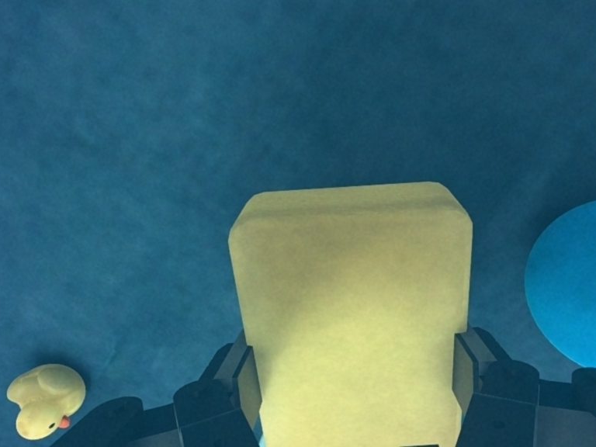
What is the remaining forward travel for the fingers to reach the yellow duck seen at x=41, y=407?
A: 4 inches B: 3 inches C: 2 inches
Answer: B
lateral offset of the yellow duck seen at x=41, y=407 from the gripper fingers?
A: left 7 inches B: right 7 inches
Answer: A
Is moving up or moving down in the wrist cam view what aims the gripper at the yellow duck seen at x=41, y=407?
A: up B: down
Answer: B
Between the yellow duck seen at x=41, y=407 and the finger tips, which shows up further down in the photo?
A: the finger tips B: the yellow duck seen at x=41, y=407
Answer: B
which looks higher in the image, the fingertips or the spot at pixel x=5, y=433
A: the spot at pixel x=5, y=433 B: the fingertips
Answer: B
